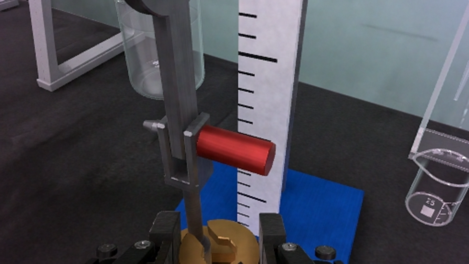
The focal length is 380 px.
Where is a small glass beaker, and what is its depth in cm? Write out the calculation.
Location: (436, 202)
Edges: (431, 225), (444, 149)
Size in the image = √((444 − 431)² + (225 − 149)²) = 77 px
Real size ≈ 5.8 cm
Distance from the camera = focal length × real size ÷ size in the image = 380 × 5.8 ÷ 77 = 28.6 cm
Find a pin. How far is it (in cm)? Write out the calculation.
Location: (245, 148)
Edges: (197, 139), (273, 160)
Size in the image = √((273 − 197)² + (160 − 139)²) = 79 px
Real size ≈ 2.3 cm
Distance from the camera = focal length × real size ÷ size in the image = 380 × 2.3 ÷ 79 = 11.1 cm
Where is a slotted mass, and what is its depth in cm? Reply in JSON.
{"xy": [236, 232], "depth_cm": 14.0}
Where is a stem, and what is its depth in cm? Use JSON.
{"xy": [198, 174], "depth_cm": 12.2}
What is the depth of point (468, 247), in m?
0.28
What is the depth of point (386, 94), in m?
0.69
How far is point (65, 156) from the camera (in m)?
0.35
